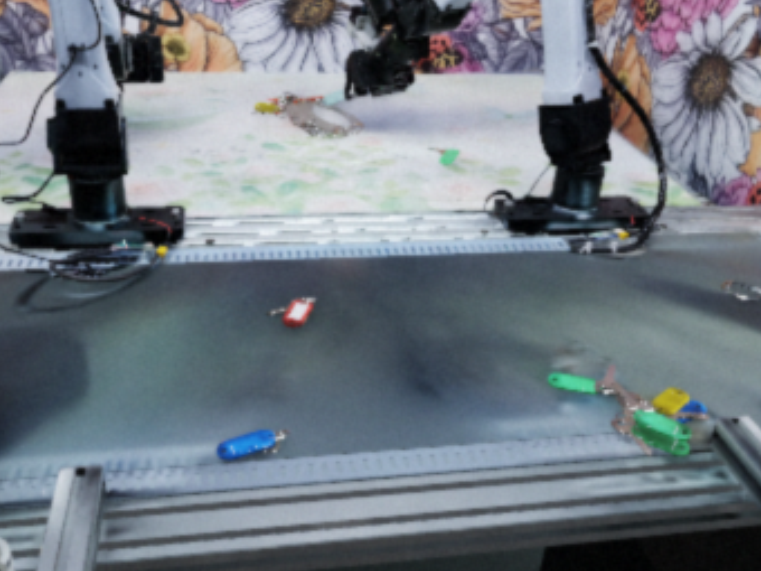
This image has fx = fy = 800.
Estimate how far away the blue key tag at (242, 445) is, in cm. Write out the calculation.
Physical size ≈ 5.5 cm
Endpoints: (217, 450), (283, 438)
Size in pixels = sqrt((283 - 217)^2 + (450 - 438)^2) = 67 px
Depth = focal length * physical size / size in pixels = 800 * 5.5 / 67 = 65.7 cm
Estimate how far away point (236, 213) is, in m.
1.05
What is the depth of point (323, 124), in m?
1.36
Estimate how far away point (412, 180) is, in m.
1.18
